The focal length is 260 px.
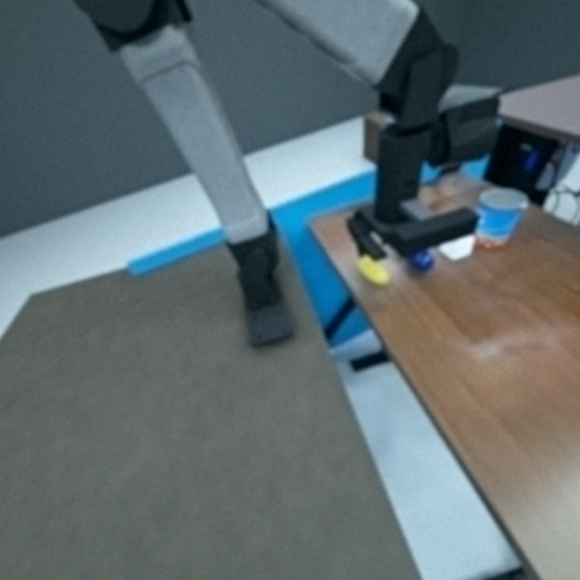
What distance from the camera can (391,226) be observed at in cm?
34.8

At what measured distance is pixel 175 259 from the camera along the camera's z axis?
2.084 ft

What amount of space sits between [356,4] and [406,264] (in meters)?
0.384

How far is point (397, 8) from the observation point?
210 millimetres

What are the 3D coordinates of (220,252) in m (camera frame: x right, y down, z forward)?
(-0.163, -0.081, 0.619)

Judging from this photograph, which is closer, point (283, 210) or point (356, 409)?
point (283, 210)

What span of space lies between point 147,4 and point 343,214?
21.16 inches

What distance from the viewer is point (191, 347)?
1.420 feet

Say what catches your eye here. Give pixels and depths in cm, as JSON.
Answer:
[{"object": "soup can", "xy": [492, 201], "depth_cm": 46.4}]

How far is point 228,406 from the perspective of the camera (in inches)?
13.72

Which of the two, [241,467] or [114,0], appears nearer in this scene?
[114,0]

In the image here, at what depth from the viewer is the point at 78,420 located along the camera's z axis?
37.5 centimetres

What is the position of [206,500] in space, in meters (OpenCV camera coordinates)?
(-0.093, 0.237, 0.277)

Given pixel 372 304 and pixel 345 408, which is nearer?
pixel 345 408

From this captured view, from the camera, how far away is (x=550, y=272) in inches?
16.83

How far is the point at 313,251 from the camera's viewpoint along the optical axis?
31.71 inches

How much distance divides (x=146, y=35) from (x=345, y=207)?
0.552 metres

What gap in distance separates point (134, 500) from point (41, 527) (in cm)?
10.9
